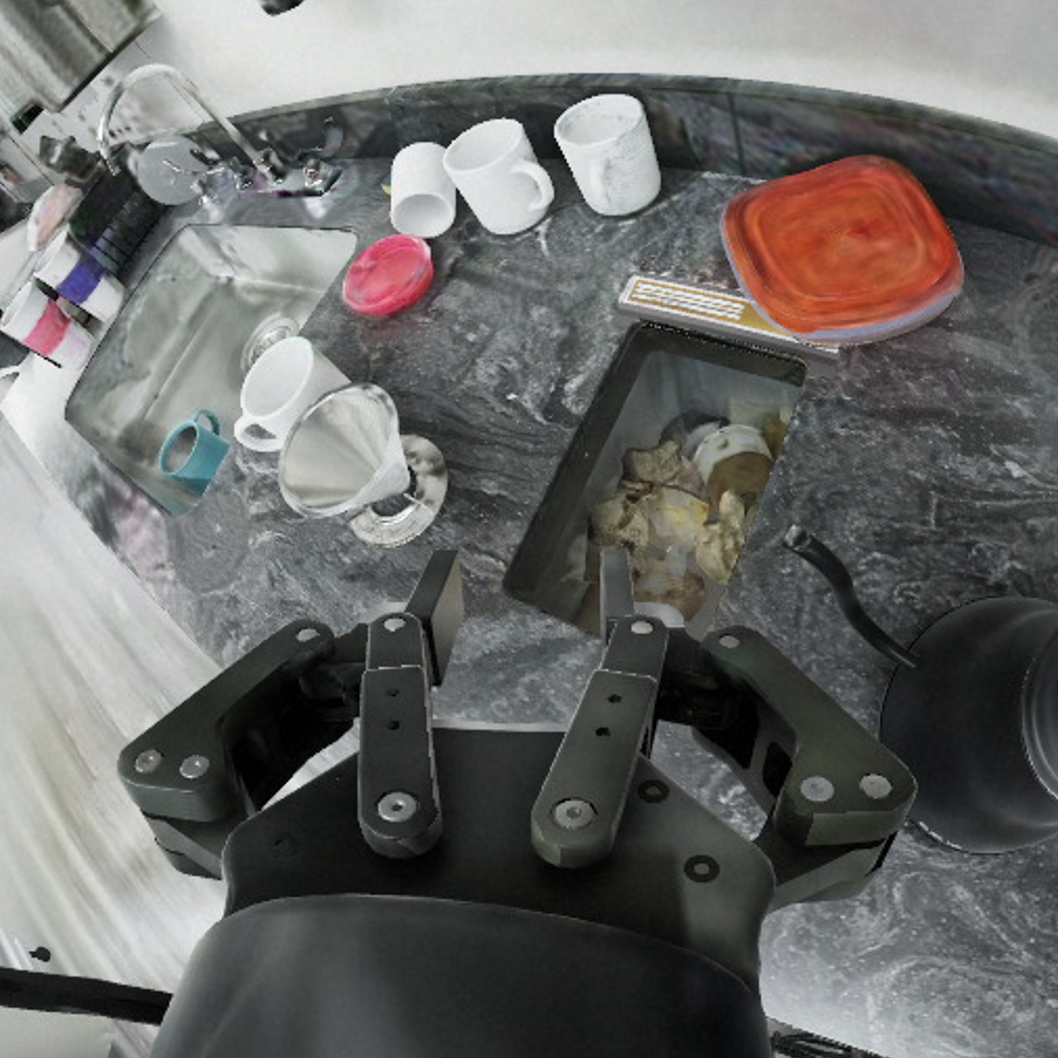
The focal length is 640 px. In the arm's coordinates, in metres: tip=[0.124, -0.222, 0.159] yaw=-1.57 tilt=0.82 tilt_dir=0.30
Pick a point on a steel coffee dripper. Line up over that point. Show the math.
Steel coffee dripper: pixel (341, 469)
Spot straight below the gripper: (668, 671)
Offset right in the image ≈ -0.240 m
Offset up in the image ≈ 0.155 m
Image right, in the arm's axes = (cos(yaw), sin(yaw)) = (cos(-1.57), sin(-1.57)) = (0.001, -1.000)
Image up, in the arm's axes = (-sin(yaw), cos(yaw)) = (1.000, 0.001)
Move = offset right * image right + offset up * image up = -0.240 * (0.001, -1.000) + 0.155 * (1.000, 0.001) = (0.155, 0.240) m
New position = tip + move = (0.124, -0.222) + (0.155, 0.240) = (0.279, 0.018) m
Distance to move = sqrt(0.155^2 + 0.240^2) = 0.286 m
Lined up to begin with (within 0.02 m)? 0.286 >= 0.02, so no
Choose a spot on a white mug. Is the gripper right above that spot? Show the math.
White mug: pixel (277, 394)
Spot straight below the gripper: (668, 671)
Offset right in the image ≈ -0.323 m
Offset up in the image ≈ 0.236 m
Image right, in the arm's axes = (cos(yaw), sin(yaw)) = (cos(-1.57), sin(-1.57)) = (0.001, -1.000)
Image up, in the arm's axes = (-sin(yaw), cos(yaw)) = (1.000, 0.001)
Move = offset right * image right + offset up * image up = -0.323 * (0.001, -1.000) + 0.236 * (1.000, 0.001) = (0.236, 0.323) m
New position = tip + move = (0.124, -0.222) + (0.236, 0.323) = (0.360, 0.101) m
Distance to move = sqrt(0.236^2 + 0.323^2) = 0.400 m
Lined up (within 0.02 m)? 0.400 >= 0.02, so no
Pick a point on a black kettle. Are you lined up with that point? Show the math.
Black kettle: pixel (931, 693)
Spot straight below the gripper: (668, 671)
Offset right in the image ≈ 0.145 m
Offset up in the image ≈ -0.035 m
Image right, in the arm's axes = (cos(yaw), sin(yaw)) = (cos(-1.57), sin(-1.57)) = (0.001, -1.000)
Image up, in the arm's axes = (-sin(yaw), cos(yaw)) = (1.000, 0.001)
Move = offset right * image right + offset up * image up = 0.145 * (0.001, -1.000) + (-0.035) * (1.000, 0.001) = (-0.035, -0.145) m
New position = tip + move = (0.124, -0.222) + (-0.035, -0.145) = (0.089, -0.367) m
Distance to move = sqrt((-0.035)^2 + (-0.145)^2) = 0.149 m
Lined up (within 0.02 m)? 0.149 >= 0.02, so no
